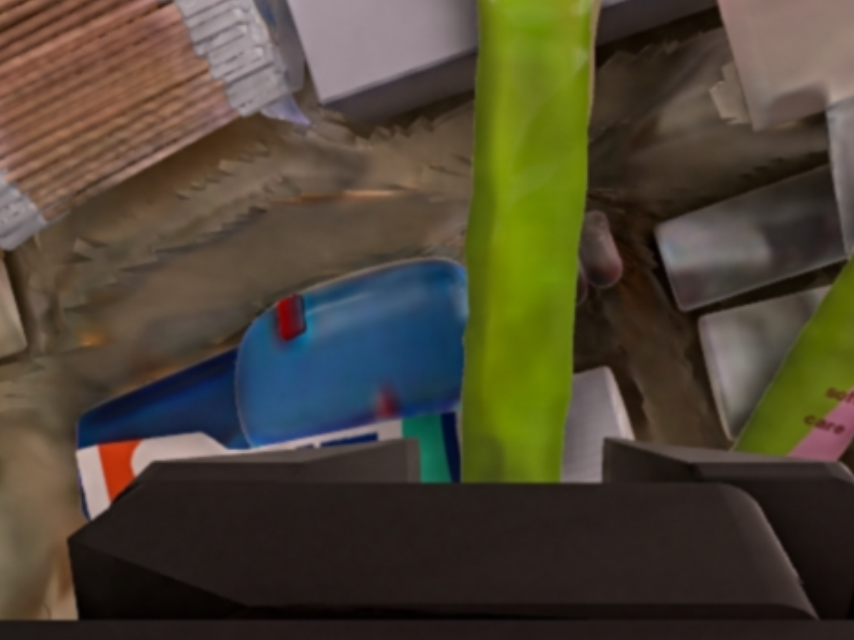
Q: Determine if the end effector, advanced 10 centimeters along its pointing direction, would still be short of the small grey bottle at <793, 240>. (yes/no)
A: No
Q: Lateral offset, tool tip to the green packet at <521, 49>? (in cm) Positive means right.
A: 0.2
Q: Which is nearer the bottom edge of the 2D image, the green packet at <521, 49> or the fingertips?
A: The fingertips
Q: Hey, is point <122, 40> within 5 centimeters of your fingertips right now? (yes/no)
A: No
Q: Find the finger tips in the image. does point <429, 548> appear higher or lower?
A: Lower
